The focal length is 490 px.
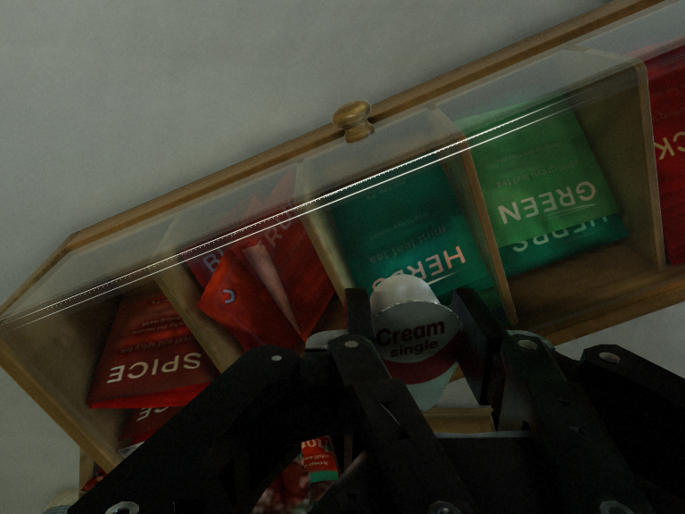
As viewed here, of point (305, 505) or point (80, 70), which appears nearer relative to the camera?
point (80, 70)

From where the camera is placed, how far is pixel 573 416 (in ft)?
0.298

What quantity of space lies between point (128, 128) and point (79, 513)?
0.751ft

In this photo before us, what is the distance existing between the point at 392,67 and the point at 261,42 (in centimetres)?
6.7

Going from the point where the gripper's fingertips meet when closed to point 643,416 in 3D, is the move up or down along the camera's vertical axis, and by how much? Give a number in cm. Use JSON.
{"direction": "down", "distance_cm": 1.9}

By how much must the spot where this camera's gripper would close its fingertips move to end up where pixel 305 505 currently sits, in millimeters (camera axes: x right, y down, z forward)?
(-44, 126, 120)

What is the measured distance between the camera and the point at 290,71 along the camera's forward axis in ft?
0.831

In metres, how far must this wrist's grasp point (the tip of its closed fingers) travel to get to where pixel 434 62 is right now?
0.149

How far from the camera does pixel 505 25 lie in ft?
0.812

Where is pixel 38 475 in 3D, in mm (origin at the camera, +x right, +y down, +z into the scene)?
(-234, 168, 384)

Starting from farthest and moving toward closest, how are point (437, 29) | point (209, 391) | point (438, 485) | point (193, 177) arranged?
point (193, 177) → point (437, 29) → point (209, 391) → point (438, 485)

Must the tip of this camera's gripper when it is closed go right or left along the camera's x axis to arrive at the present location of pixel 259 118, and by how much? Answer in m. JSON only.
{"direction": "left", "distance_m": 0.066}

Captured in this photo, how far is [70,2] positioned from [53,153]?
7.7 cm

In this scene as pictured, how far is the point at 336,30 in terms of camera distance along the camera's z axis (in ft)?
0.805

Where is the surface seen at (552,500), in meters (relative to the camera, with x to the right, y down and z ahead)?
(0.035, 0.040, 0.081)

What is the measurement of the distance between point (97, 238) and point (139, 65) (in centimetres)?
9.2

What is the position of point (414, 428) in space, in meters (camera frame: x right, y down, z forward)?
(0.013, 0.030, 0.086)

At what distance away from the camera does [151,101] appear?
0.257 meters

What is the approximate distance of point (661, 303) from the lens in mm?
214

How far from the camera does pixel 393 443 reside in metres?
0.083

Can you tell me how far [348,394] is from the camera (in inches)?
3.97

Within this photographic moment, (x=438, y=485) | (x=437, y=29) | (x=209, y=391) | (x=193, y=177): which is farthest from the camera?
(x=193, y=177)

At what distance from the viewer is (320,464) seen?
30.8cm

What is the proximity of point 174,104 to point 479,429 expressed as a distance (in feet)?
0.960

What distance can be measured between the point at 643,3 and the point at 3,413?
0.458m

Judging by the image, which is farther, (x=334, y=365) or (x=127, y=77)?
(x=127, y=77)

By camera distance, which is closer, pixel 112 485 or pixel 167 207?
pixel 112 485
